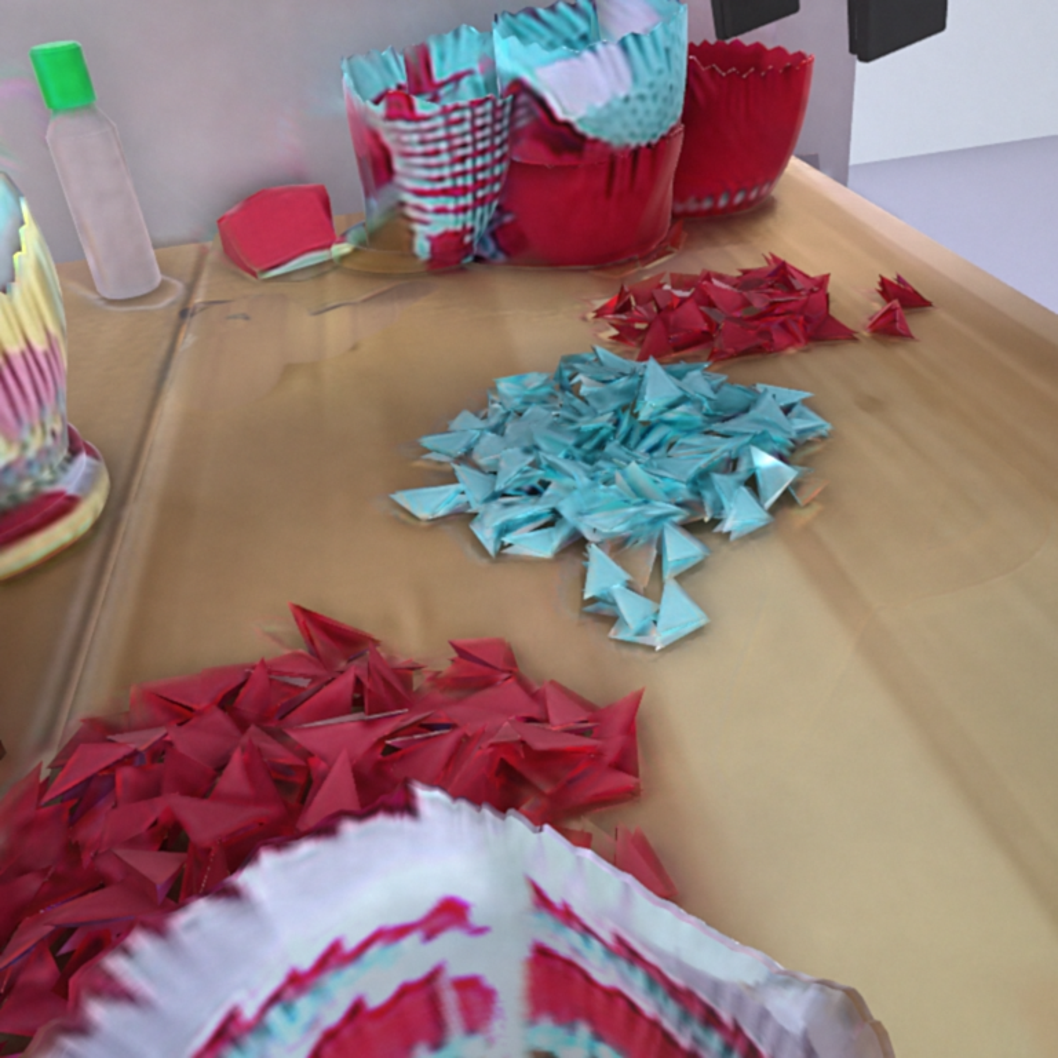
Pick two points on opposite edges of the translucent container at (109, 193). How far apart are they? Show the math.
Physical span ≈ 3.7 cm
Opposite edges: (70, 210), (134, 189)
Apparent span = √((134 − 70)² + (210 − 189)²) = 67 px
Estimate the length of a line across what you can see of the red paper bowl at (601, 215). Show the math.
Physical span ≈ 10.2 cm
Opposite edges: (487, 223), (672, 189)
Apparent span = √((672 − 487)² + (223 − 189)²) = 188 px
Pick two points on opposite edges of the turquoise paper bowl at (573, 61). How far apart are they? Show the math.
Physical span ≈ 9.5 cm
Opposite edges: (497, 82), (684, 82)
Apparent span = 684 − 497 = 187 px
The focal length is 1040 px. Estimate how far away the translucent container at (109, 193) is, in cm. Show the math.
Distance = focal length × physical span ÷ apparent span = 1040 × 3.7 ÷ 67 = 57.4 cm
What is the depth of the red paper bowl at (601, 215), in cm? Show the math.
Distance = focal length × physical span ÷ apparent span = 1040 × 10.2 ÷ 188 = 56.4 cm
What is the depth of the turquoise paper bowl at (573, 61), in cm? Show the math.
Distance = focal length × physical span ÷ apparent span = 1040 × 9.5 ÷ 187 = 52.8 cm
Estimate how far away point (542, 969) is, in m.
0.186
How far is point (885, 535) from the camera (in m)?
0.328
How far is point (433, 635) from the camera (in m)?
0.307
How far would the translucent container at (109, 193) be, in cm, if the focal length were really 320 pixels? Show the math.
Distance = focal length × physical span ÷ apparent span = 320 × 3.7 ÷ 67 = 17.7 cm
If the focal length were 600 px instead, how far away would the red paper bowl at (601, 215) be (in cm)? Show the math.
Distance = focal length × physical span ÷ apparent span = 600 × 10.2 ÷ 188 = 32.6 cm
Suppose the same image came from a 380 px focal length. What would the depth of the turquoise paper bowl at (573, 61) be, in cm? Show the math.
Distance = focal length × physical span ÷ apparent span = 380 × 9.5 ÷ 187 = 19.3 cm
